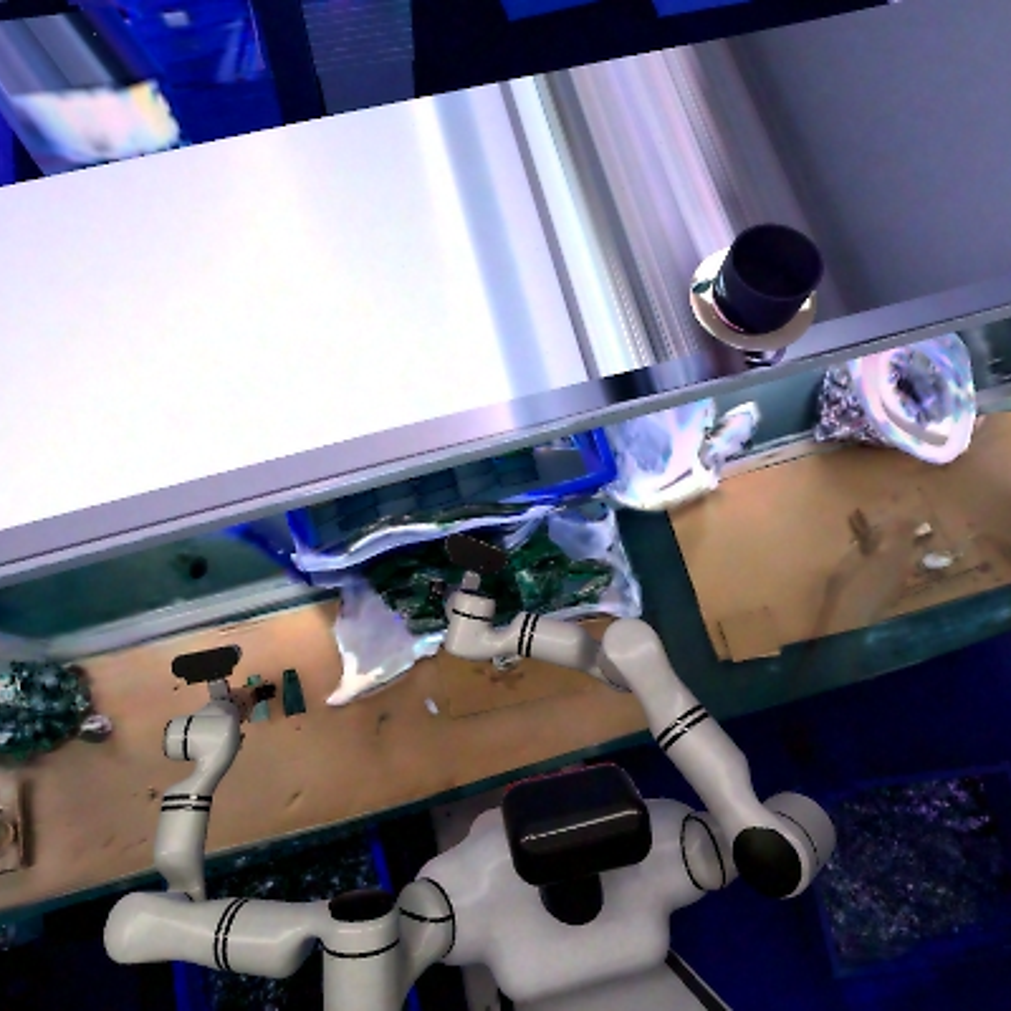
Depth reading at the white plastic bag at <352, 557> in meters? Around 1.19 meters.
Please check if the black pot at <744, 296>'s width goes beyond 0.21 meters. No.
Say the depth of the black pot at <744, 296>. I need it in meters. Around 0.84 meters.
If you stretched a string from the crate at <921, 895> straight to the white plastic bag at <352, 557>, how long would it be in meters? Around 1.79 meters.
What distance is the large brown cardboard sheet at <863, 547> from the camera at in meters? Around 1.33 meters.
